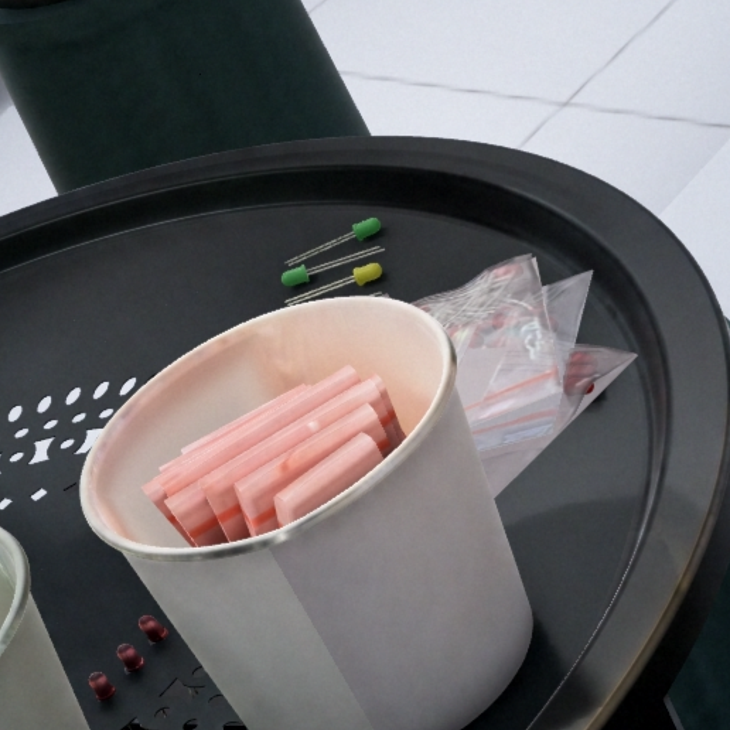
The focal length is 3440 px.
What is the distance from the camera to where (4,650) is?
870 millimetres

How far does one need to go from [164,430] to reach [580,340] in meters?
0.157

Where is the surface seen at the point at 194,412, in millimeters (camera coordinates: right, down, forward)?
(-47, 13, 945)

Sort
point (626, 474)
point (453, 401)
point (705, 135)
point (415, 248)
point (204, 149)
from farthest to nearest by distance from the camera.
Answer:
point (705, 135), point (204, 149), point (415, 248), point (626, 474), point (453, 401)

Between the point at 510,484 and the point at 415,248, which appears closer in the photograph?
the point at 510,484

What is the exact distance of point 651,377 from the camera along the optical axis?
100.1 cm

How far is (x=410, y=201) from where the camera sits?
1.144 metres

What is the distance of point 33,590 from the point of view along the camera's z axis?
104.7 cm

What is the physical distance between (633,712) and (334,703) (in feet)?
0.255

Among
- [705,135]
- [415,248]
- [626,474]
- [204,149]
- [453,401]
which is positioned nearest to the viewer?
[453,401]

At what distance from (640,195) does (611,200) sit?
5.274ft

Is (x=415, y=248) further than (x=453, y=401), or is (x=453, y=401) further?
(x=415, y=248)

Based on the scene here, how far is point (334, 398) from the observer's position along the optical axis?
2.890 ft

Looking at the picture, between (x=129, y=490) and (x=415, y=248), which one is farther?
(x=415, y=248)

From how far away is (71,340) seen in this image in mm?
1163

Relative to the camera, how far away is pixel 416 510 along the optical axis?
2.865ft

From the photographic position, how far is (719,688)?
1.819 m

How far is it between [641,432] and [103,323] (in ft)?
0.808

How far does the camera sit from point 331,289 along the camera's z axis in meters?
1.117

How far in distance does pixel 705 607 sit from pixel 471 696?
0.066m

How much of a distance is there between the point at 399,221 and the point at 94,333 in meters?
0.111

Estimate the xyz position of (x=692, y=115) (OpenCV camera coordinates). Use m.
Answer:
(0.261, -0.199, 2.741)

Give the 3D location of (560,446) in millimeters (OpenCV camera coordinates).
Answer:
(57, 24, 997)
